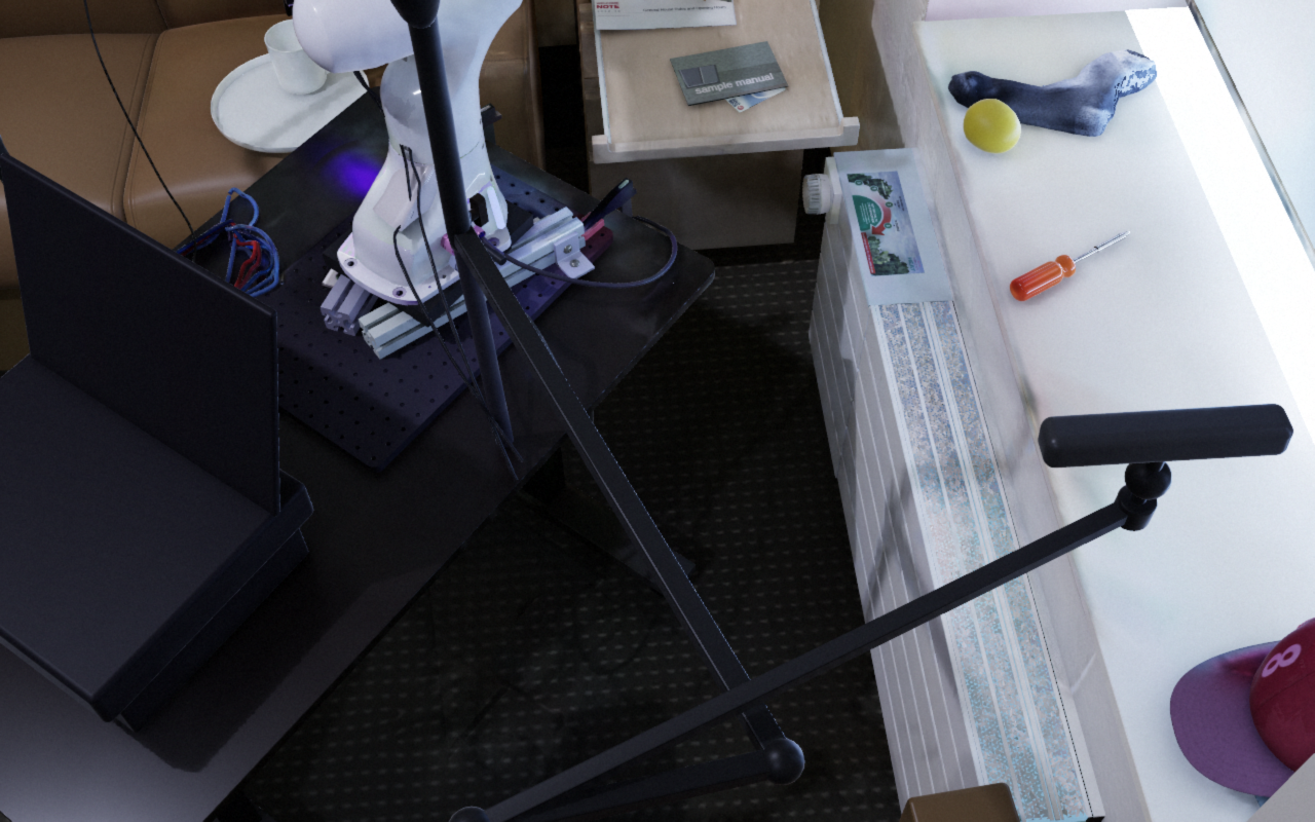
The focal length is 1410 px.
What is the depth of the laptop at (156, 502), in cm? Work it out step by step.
Actual size: about 48.9 cm
Edge pixels: (156, 240), (156, 713)
Size in pixels = 713 - 240 = 473 px
Depth = focal length * actual size / size in pixels = 1410 * 48.9 / 473 = 145.8 cm
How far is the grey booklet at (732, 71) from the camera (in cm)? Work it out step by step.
Actual size: about 15.2 cm
Edge pixels: (679, 82), (777, 63)
Size in pixels = sqrt((777 - 679)^2 + (82 - 63)^2) = 100 px
Depth = focal length * actual size / size in pixels = 1410 * 15.2 / 100 = 214.3 cm
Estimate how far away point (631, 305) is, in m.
1.778
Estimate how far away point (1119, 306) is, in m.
1.728
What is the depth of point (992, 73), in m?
1.976
